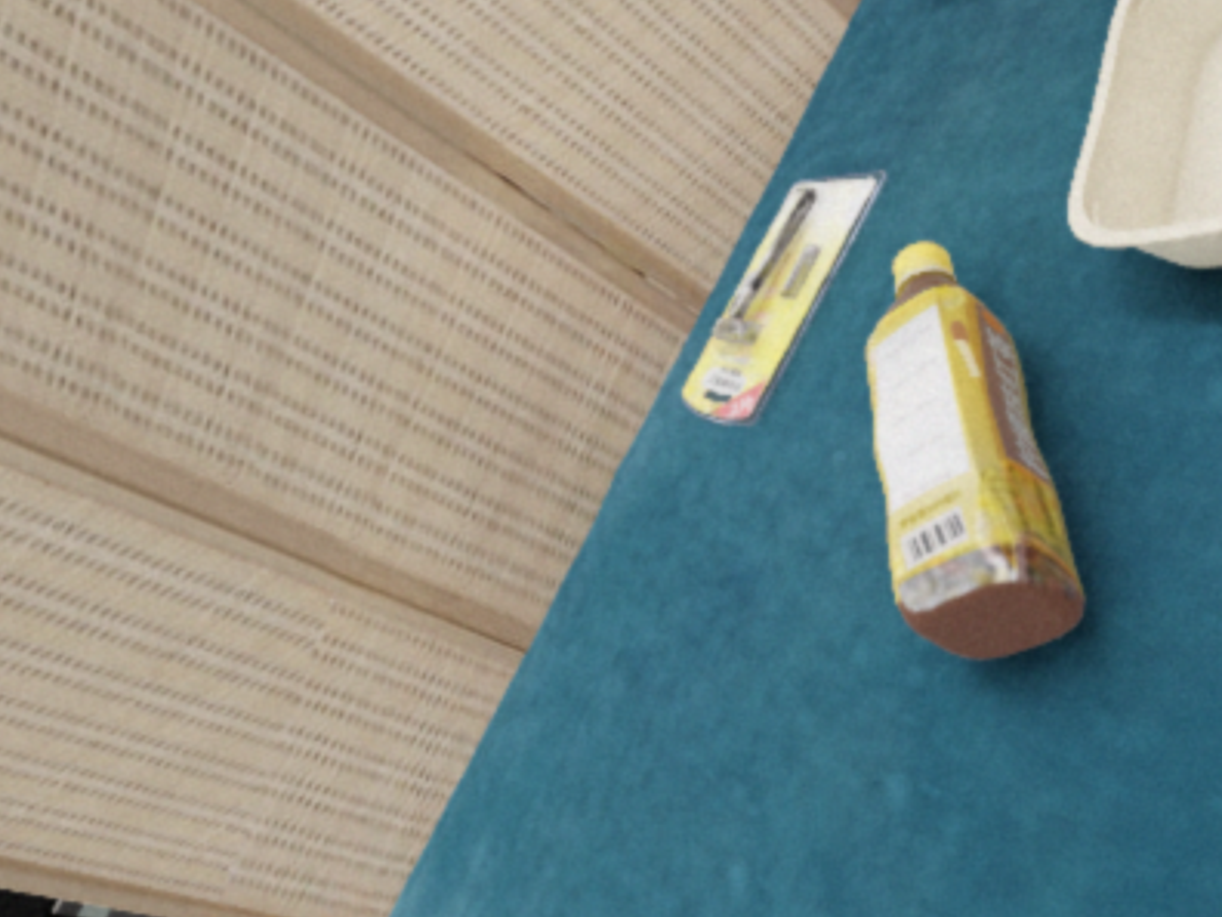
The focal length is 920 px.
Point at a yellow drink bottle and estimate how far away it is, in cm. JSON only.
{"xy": [973, 470], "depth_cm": 35.5}
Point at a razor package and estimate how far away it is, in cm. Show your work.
Position in the image: (791, 254)
Edges: (712, 419), (842, 176)
Size in the image = sqrt((842 - 712)**2 + (419 - 176)**2) = 276 px
Physical size ~ 19.7 cm
Distance from the camera = focal length * physical size / size in the image = 920 * 19.7 / 276 = 65.7 cm
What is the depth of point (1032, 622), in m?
0.344
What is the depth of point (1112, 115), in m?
0.420
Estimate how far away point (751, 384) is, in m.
0.605
